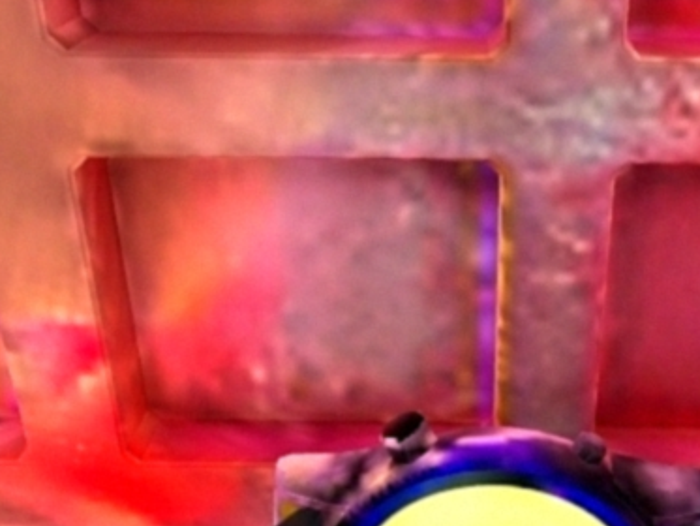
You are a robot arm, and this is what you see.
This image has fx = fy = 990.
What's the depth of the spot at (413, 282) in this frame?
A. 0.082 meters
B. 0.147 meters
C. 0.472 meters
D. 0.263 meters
B.
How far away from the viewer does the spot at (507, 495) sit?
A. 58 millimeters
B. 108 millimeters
B.
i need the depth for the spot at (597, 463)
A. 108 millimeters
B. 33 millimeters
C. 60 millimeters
A.
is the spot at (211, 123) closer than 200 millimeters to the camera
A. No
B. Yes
B.
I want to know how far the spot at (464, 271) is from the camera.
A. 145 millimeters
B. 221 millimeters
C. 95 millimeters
A.
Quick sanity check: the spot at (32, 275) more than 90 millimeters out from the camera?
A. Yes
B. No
A.
